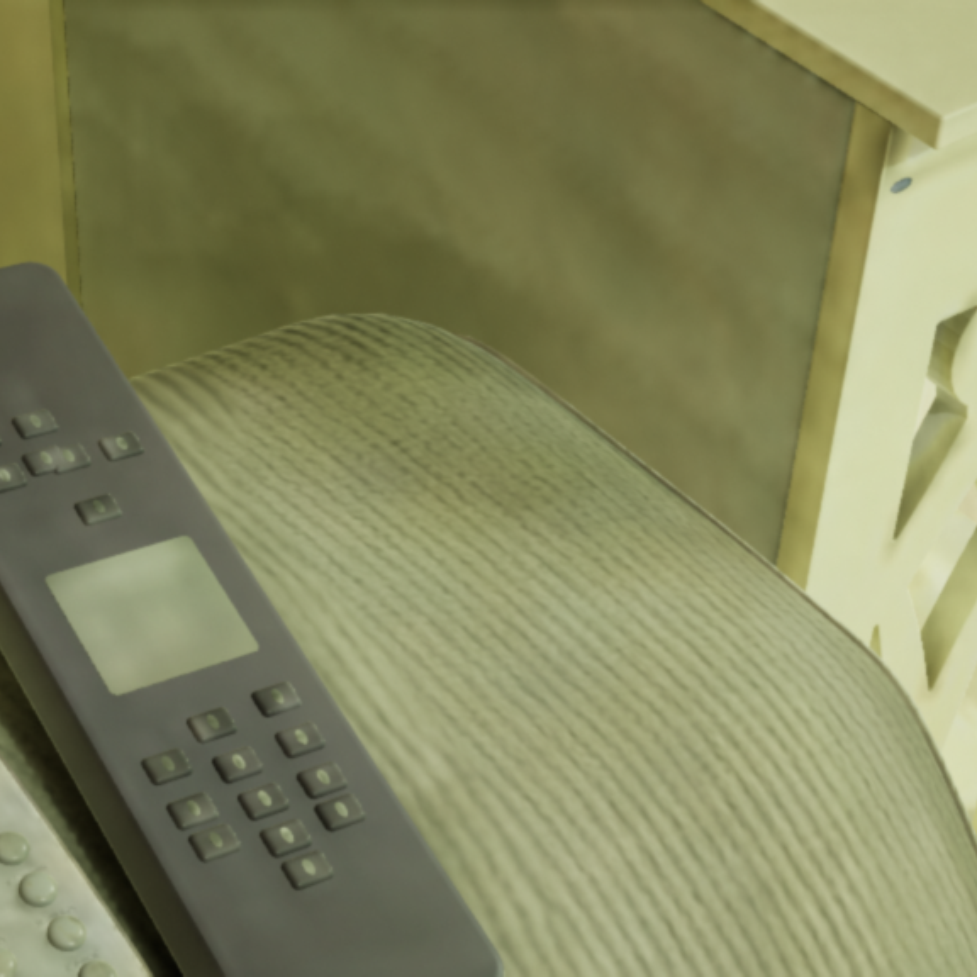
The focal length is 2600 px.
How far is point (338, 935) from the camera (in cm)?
46.9
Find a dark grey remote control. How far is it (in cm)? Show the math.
Location: (165, 706)
Endpoints: (44, 728), (260, 588)
Size in pixels = √((260 - 44)² + (728 - 588)²) = 257 px
True size ≈ 5.2 cm
Distance = focal length × true size / size in pixels = 2600 × 5.2 / 257 = 52.6 cm
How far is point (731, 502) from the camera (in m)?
0.682
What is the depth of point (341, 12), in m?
0.761
